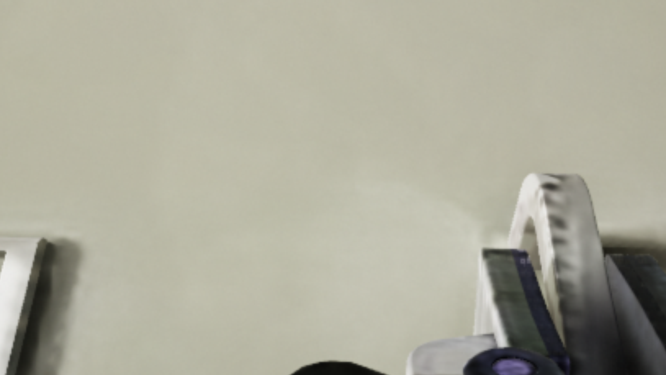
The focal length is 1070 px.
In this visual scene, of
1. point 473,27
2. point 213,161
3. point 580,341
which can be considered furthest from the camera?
point 473,27

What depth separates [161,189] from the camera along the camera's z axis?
0.706ft

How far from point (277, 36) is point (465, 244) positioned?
72mm

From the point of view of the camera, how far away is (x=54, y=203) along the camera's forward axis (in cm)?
21.2

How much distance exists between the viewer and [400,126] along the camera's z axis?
228mm

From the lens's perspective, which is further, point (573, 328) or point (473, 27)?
point (473, 27)

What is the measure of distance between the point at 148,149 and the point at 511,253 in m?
0.090

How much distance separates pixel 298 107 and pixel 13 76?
64mm

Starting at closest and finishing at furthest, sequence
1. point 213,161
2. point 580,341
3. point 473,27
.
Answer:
point 580,341, point 213,161, point 473,27

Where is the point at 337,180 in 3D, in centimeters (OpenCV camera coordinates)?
(0.1, -0.1, 21.7)

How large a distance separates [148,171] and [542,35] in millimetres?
97

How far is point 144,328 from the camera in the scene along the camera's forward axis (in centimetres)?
19.3

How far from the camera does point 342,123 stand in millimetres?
228

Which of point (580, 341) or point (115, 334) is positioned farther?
point (115, 334)

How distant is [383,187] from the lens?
21.7 centimetres

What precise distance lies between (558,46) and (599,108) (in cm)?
2.1

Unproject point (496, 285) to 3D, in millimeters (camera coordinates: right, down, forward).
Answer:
(23, 14, 152)

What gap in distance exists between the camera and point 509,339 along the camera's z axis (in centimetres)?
13.6

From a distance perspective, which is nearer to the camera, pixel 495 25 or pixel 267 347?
pixel 267 347

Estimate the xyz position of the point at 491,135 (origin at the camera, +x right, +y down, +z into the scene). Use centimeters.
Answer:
(3.3, -1.1, 22.7)

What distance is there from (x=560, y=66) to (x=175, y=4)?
91 millimetres

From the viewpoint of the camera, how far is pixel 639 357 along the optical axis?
0.148 meters

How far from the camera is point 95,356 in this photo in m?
0.189
